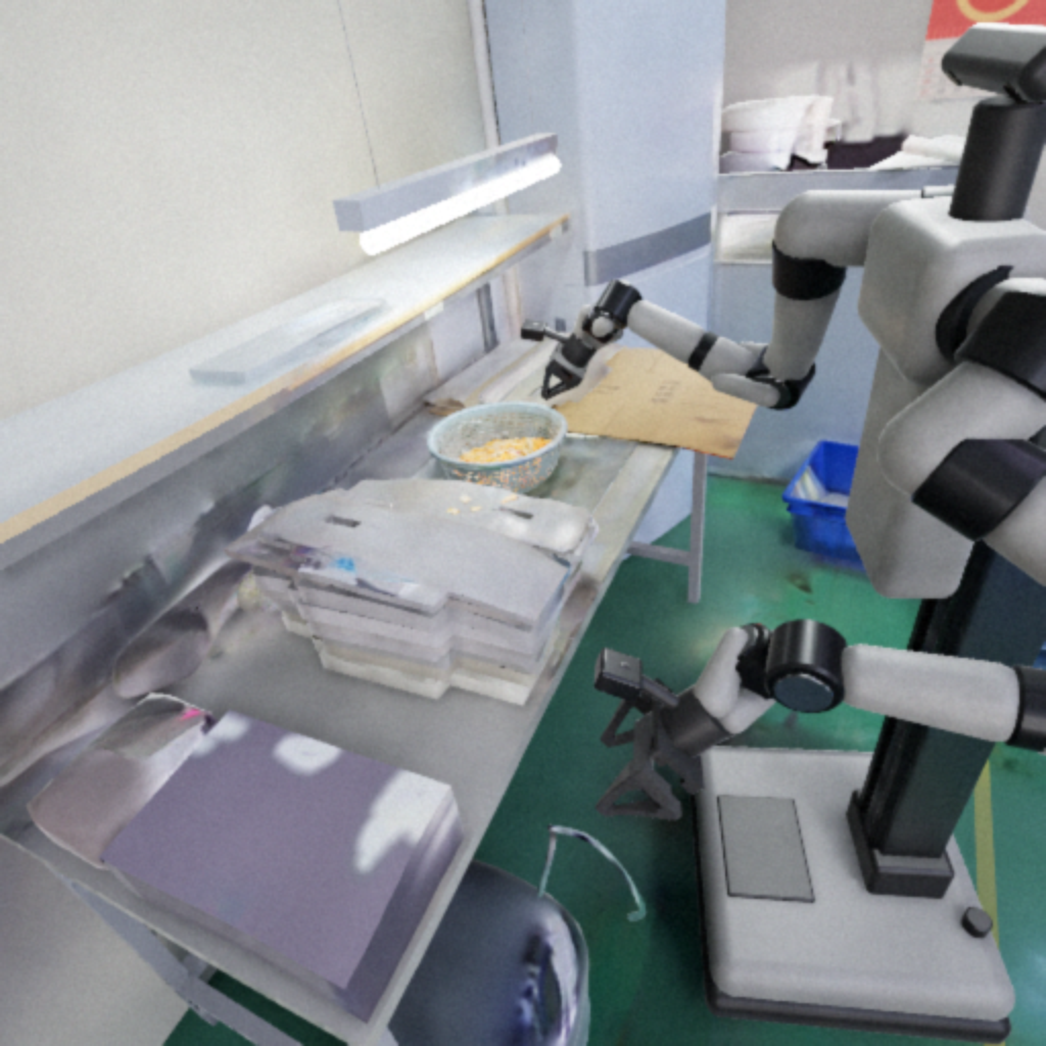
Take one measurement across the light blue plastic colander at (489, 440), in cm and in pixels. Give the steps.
True span: about 25.9 cm
Opposite edges: (433, 428), (559, 455)
Apparent span = sqrt((559 - 433)^2 + (455 - 428)^2) = 129 px
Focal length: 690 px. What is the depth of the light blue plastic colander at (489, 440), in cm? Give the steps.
Depth = focal length * true span / apparent span = 690 * 25.9 / 129 = 138.5 cm
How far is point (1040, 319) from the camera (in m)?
0.511
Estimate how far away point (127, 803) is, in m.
0.770
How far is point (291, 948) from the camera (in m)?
0.623
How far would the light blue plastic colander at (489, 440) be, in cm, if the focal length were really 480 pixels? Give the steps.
Depth = focal length * true span / apparent span = 480 * 25.9 / 129 = 96.4 cm
